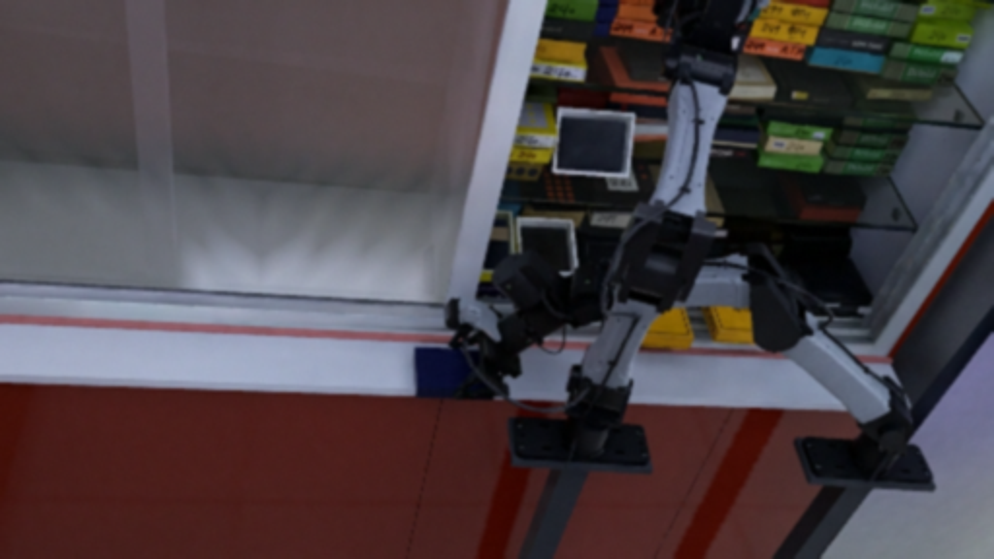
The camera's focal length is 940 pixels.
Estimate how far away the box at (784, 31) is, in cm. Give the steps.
True size: about 10.7 cm
Opposite edges: (751, 27), (817, 35)
Size in pixels = sqrt((817 - 751)^2 + (35 - 27)^2) = 66 px
Distance from the camera = focal length * true size / size in pixels = 940 * 10.7 / 66 = 152.4 cm
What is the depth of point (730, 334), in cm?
154.0
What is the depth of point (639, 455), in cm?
138.0
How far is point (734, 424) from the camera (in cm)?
158.6
